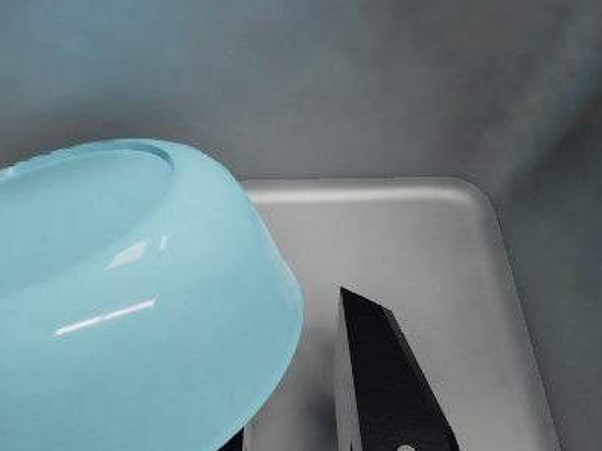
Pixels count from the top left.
<question>Distance from pixel (272, 115) to pixel (480, 241)?
A. 16 centimetres
B. 26 centimetres
C. 6 centimetres
D. 10 centimetres</question>
<answer>C</answer>
<question>Depth estimate for pixel (456, 14), please.
A. 62 centimetres
B. 13 centimetres
C. 134 centimetres
D. 29 centimetres</question>
<answer>B</answer>
<question>What's the depth of pixel (491, 156) in this frame?
A. 16 centimetres
B. 10 centimetres
C. 3 centimetres
D. 6 centimetres</question>
<answer>A</answer>
<question>depth check: pixel (272, 115) beyond pixel (34, 390)?
A. No
B. Yes</question>
<answer>B</answer>
